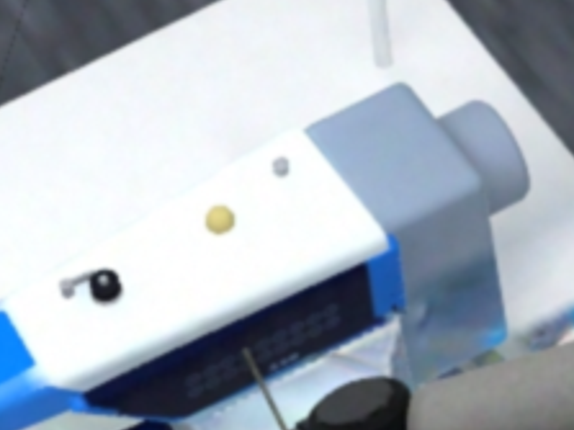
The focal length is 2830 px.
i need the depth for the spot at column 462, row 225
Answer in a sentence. Its depth is about 6.3 feet.
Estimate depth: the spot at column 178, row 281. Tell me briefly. 6.1 feet or so.
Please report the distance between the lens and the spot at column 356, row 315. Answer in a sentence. Its depth is about 6.3 feet.
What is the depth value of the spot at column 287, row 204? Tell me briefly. About 6.2 feet from the camera.
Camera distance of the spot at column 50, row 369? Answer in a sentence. Its depth is about 6.0 feet.
